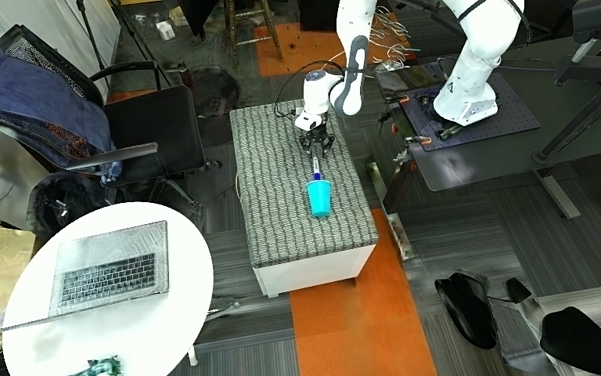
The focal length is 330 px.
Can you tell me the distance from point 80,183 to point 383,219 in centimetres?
155.2

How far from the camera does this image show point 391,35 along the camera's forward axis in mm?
2712

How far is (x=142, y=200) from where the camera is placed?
6.458 feet

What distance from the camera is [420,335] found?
5.169ft

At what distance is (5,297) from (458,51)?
3160 millimetres

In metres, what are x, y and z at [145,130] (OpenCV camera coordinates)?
(-0.738, -0.273, 1.568)

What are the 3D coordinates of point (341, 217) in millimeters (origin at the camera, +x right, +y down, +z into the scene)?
(155, 111, 1246)

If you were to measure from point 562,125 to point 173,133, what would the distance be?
1611mm

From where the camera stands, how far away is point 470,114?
1180mm

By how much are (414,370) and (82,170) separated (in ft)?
5.579

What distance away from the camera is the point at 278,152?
140.5 cm

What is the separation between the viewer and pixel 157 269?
39.29 inches

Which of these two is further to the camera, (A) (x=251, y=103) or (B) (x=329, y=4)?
(B) (x=329, y=4)

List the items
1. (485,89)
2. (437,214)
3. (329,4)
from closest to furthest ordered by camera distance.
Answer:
1. (485,89)
2. (437,214)
3. (329,4)

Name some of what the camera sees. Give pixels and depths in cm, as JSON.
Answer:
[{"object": "tripod", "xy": [118, 1], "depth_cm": 173.4}, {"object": "blue cup", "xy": [316, 189], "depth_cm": 121.7}, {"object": "office chair", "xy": [146, 144], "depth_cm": 132.0}, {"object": "laptop", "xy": [95, 287], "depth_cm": 97.4}, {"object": "dark red cylinder", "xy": [192, 88], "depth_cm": 232.7}, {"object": "stool", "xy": [231, 12], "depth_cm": 219.1}]

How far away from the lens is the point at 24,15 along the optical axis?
1642 millimetres

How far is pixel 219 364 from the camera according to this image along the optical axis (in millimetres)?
1527

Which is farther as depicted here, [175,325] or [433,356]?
[433,356]
